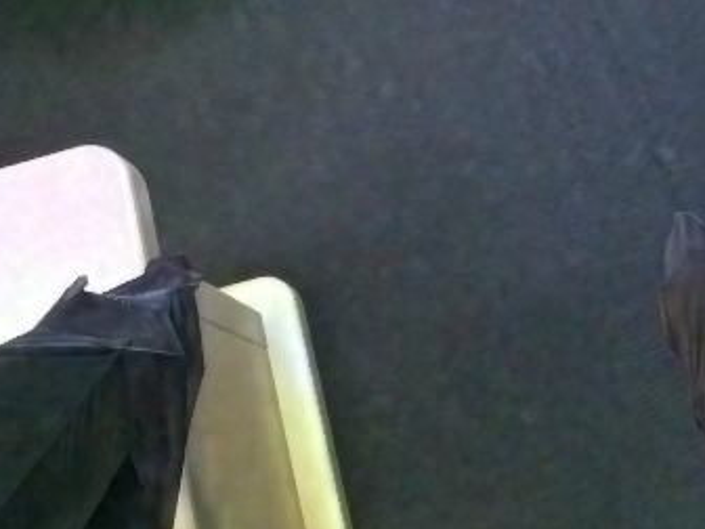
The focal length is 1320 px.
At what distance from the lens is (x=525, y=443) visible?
27.3 centimetres

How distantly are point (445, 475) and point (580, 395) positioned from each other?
32mm

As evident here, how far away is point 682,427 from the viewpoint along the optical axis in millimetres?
268

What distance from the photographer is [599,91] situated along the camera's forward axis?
283 mm

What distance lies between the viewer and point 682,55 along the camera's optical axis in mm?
281

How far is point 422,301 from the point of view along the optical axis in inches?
11.09

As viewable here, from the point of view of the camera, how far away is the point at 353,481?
278 millimetres

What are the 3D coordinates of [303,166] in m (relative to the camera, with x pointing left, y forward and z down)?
(0.011, 0.292, -0.022)

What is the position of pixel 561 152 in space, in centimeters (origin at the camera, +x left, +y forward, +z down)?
(-4.5, 28.2, -2.4)

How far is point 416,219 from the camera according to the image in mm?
285

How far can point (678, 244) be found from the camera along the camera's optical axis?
0.447ft

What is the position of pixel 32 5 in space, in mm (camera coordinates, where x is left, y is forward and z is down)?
(76, 311, -61)

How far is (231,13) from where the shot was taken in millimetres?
301
